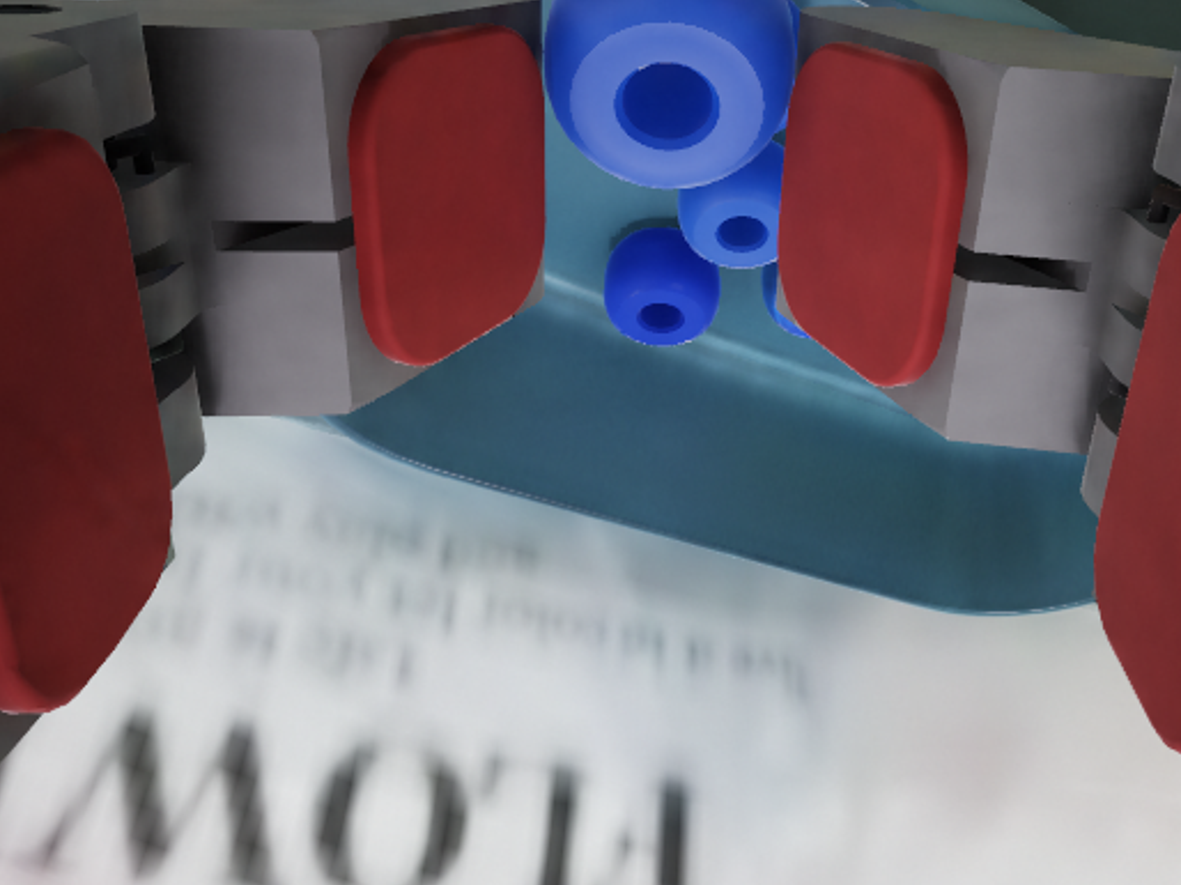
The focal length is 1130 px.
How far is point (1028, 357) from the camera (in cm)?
10.2
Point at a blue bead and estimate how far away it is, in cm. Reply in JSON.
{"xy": [678, 54], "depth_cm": 11.8}
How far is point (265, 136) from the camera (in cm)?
9.3
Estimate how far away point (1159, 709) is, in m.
0.067
